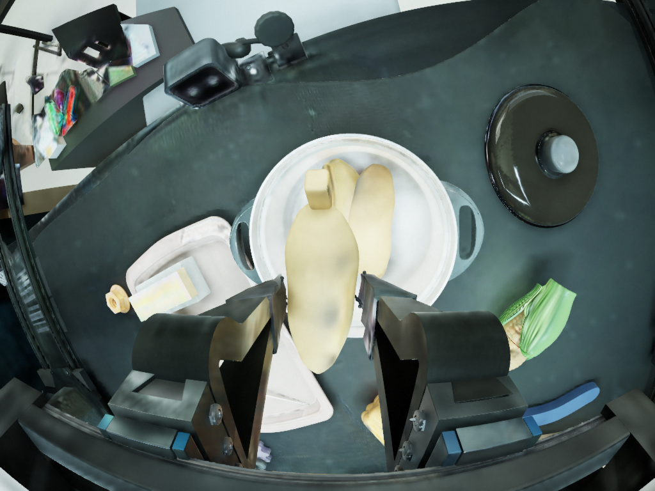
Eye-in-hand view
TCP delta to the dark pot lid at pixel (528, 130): right 14.6cm, up 9.1cm, forward 5.7cm
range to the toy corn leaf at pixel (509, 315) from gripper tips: 15.4cm
